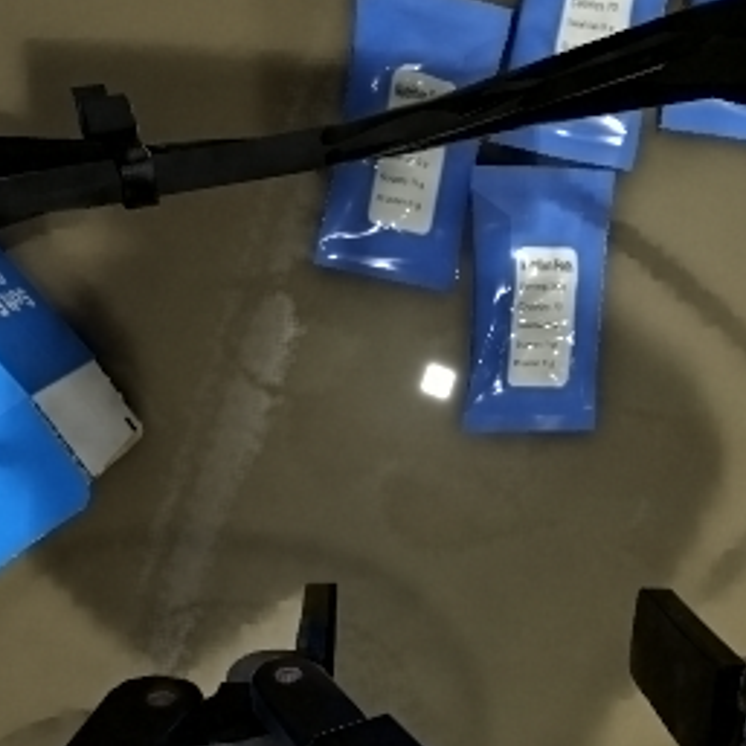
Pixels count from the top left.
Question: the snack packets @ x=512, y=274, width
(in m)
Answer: 0.045 m

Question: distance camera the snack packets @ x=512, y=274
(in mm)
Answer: 242 mm

